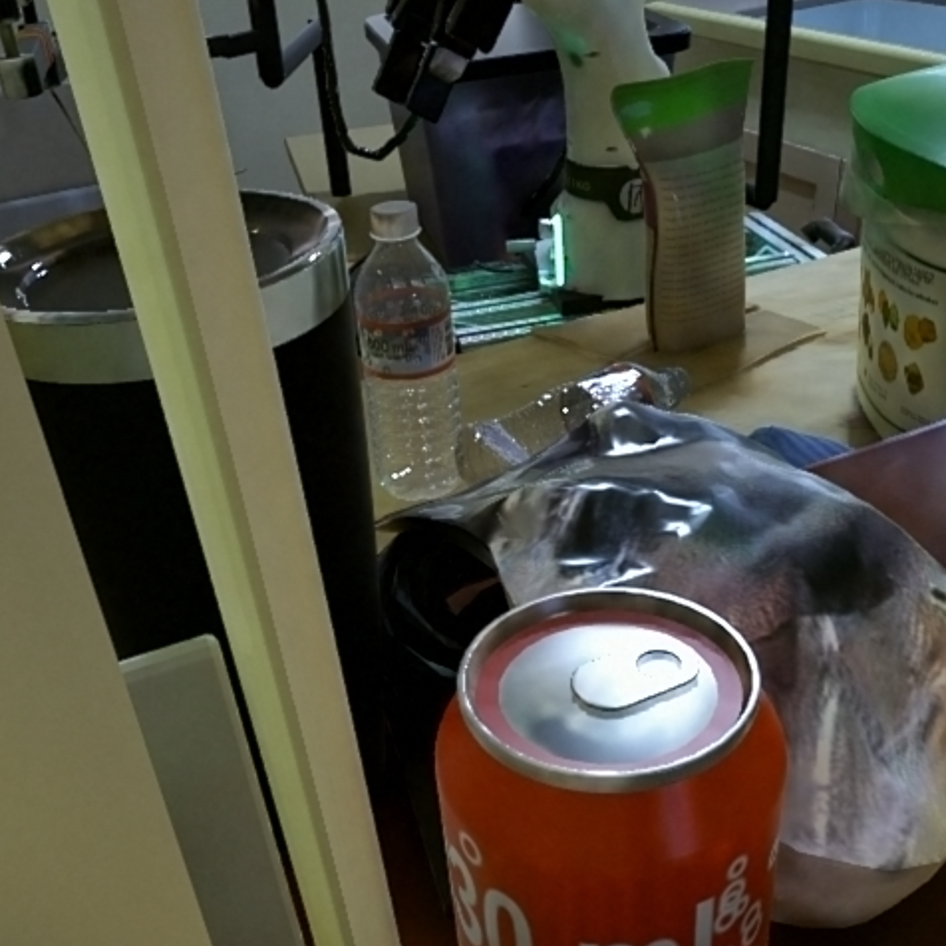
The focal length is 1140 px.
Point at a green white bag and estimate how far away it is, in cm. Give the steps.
Location: (688, 229)
Endpoints: (682, 73), (725, 341)
Apparent span = √((725 - 682)² + (341 - 73)²) = 271 px
Physical span ≈ 21.4 cm
Distance from the camera = focal length · physical span / apparent span = 1140 · 21.4 / 271 = 90.0 cm
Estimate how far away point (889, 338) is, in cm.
76.9
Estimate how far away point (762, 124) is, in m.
1.591
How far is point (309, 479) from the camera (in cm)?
27.1
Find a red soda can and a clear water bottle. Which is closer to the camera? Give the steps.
Red soda can: pixel (561, 841), depth ≈ 18.6 cm
Clear water bottle: pixel (406, 370), depth ≈ 74.5 cm
Compare the depths: 18.6 < 74.5
Closer to the camera: red soda can
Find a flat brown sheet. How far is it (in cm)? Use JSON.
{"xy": [613, 338], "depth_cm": 100.7}
